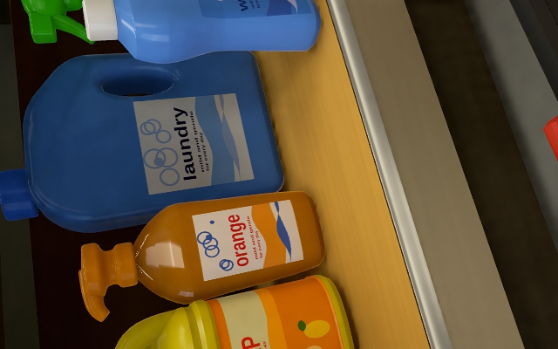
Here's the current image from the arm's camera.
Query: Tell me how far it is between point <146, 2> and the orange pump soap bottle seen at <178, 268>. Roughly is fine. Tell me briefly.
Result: My estimate is 8 in.
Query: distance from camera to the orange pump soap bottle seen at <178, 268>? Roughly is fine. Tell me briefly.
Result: Around 15 in.
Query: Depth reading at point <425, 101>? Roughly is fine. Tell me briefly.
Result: That's 13 in.
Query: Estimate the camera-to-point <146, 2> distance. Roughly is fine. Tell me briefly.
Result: 13 in or so.
